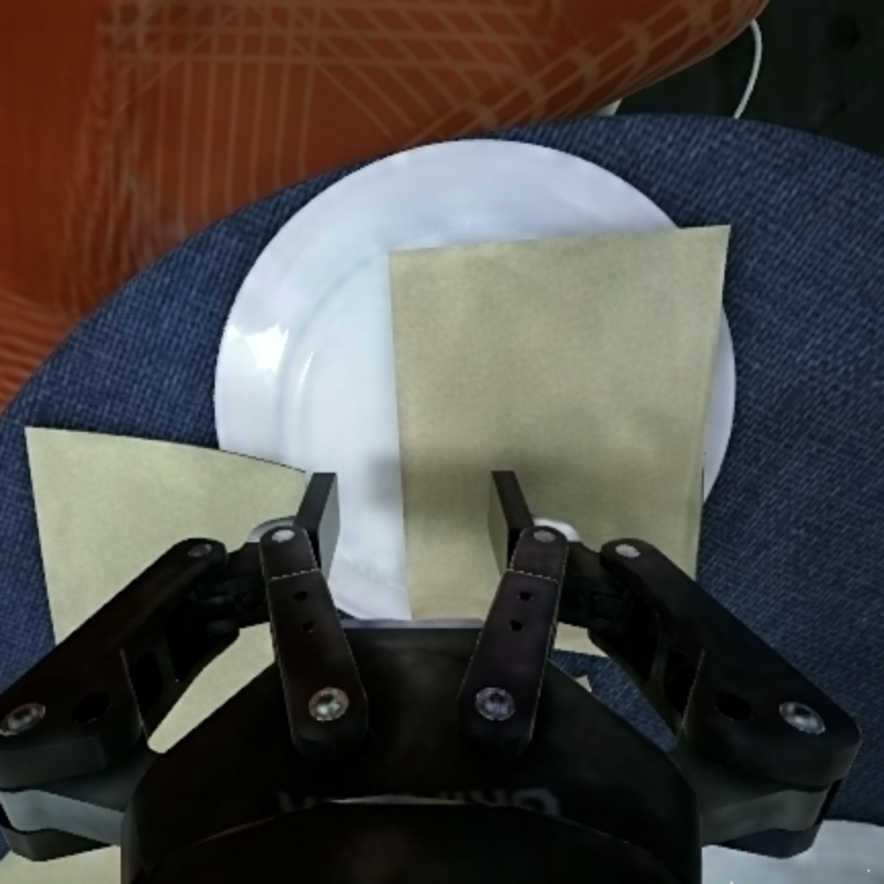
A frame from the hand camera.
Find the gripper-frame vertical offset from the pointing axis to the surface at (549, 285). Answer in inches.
2.7 inches up.
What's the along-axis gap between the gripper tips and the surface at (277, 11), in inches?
Around 12.2 inches.
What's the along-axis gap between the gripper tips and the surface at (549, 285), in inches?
Around 0.4 inches.
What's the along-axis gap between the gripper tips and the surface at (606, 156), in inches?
Around 1.2 inches.
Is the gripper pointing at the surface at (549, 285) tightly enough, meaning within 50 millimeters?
No.
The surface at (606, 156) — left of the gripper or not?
No.
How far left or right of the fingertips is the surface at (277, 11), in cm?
9.9 centimeters to the left.
